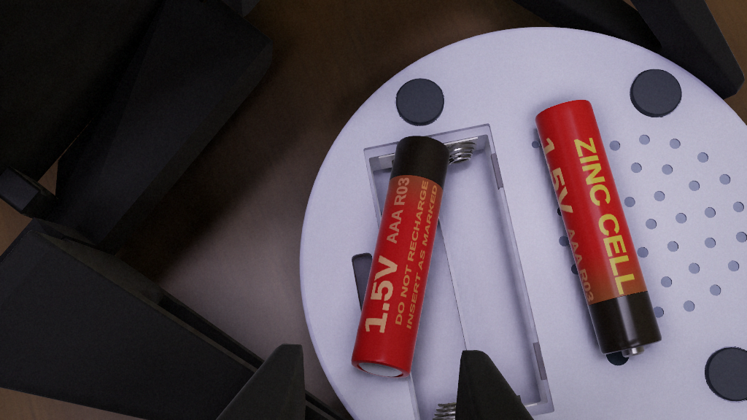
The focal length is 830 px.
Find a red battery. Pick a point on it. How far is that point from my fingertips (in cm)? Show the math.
Where the fingertips would meet: pixel (381, 381), depth ≈ 11.1 cm
Red battery: pixel (392, 340), depth ≈ 13.6 cm
Ahead = object depth - fingertip depth = 13.6 - 11.1 = 2.5 cm
Right of the fingertips ≈ 0.2 cm
Down from the fingertips ≈ -0.2 cm
Straight-line distance = √(ahead² + right² + down²) = √(2.5² + 0.2² + (-0.2)²) = 2.5 cm
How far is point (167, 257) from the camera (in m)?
0.19
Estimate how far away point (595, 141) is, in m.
0.14
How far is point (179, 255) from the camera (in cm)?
19.4
